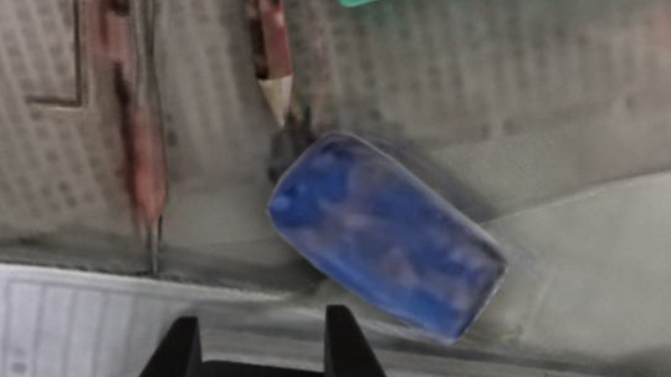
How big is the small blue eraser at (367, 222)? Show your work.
Actual size ~ 4.9 cm
Opposite edges: (293, 164), (480, 312)
Size in the image = sqrt((480 - 293)**2 + (312 - 164)**2) = 238 px
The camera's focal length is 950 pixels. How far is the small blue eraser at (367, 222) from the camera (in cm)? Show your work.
Distance = focal length * actual size / size in the image = 950 * 4.9 / 238 = 19.6 cm
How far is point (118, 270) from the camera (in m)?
0.200
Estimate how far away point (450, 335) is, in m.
0.194
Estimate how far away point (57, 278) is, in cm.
19.5
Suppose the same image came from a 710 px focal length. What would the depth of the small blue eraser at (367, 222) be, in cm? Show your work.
Distance = focal length * actual size / size in the image = 710 * 4.9 / 238 = 14.6 cm
